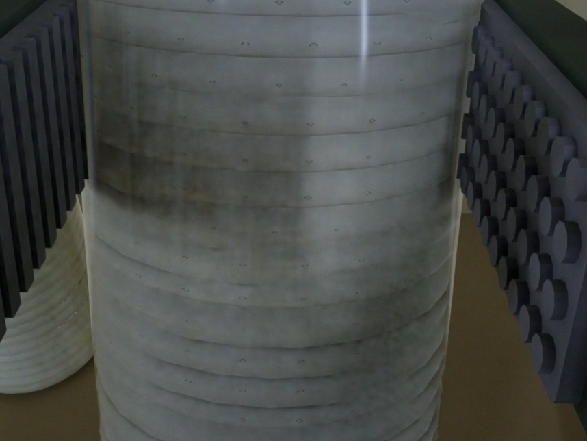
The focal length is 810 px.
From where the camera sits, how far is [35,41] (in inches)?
3.05

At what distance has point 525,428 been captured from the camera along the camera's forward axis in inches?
9.46

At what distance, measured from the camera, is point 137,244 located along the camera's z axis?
0.093 meters

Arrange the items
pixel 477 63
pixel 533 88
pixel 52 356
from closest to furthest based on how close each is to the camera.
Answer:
1. pixel 533 88
2. pixel 477 63
3. pixel 52 356

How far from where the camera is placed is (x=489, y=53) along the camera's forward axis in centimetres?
8.4

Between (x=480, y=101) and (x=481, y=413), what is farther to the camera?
(x=481, y=413)

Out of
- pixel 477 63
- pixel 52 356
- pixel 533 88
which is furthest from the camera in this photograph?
pixel 52 356

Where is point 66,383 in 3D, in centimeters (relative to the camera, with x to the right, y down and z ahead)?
(-7.1, 5.1, 25.1)

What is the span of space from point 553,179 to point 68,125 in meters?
0.052

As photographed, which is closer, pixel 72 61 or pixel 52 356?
pixel 72 61

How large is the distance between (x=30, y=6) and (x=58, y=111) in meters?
0.011

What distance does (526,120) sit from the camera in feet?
0.231

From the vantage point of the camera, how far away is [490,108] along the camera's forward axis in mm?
83

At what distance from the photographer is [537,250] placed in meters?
0.069

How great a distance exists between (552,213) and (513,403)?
0.196 meters

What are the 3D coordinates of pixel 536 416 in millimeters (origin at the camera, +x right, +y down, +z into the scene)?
(72, 58, 243)

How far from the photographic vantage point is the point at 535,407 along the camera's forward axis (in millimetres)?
245

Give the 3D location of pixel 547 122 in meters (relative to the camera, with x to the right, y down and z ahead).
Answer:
(0.020, -0.008, 0.065)

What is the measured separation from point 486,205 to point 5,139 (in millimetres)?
49

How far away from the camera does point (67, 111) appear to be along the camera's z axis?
0.088 meters

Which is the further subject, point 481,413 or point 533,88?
point 481,413
